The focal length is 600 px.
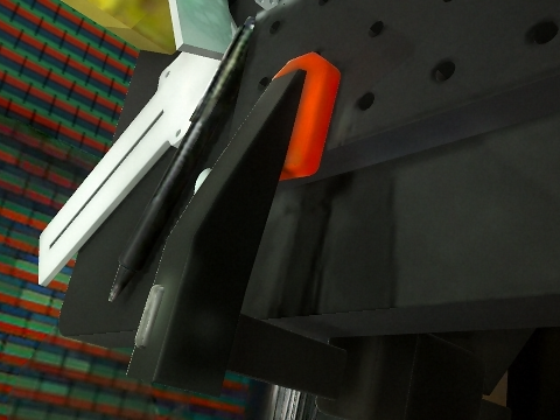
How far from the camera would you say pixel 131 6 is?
0.959 ft

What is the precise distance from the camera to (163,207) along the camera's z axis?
9.66 inches

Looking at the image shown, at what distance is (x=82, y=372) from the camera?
0.932 m

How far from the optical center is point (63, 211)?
335mm

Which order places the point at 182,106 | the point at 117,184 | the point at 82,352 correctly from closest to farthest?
the point at 182,106, the point at 117,184, the point at 82,352

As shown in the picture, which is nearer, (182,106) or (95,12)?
(182,106)

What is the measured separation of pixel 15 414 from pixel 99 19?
2.356 ft

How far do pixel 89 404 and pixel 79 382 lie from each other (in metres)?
0.038

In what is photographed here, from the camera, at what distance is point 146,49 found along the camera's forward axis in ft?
1.140

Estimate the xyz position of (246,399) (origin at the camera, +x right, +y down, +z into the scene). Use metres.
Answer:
(-0.062, 0.354, 1.119)

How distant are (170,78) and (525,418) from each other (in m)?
0.223

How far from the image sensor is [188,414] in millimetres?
1035

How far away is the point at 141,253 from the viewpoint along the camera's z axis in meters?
0.246

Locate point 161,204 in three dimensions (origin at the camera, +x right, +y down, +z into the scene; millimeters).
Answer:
(-48, -2, 245)

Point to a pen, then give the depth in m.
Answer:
(235, 58), 0.244 m

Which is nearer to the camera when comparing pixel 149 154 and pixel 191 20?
pixel 191 20

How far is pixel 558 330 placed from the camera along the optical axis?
251 mm

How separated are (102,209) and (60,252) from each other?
0.040 meters
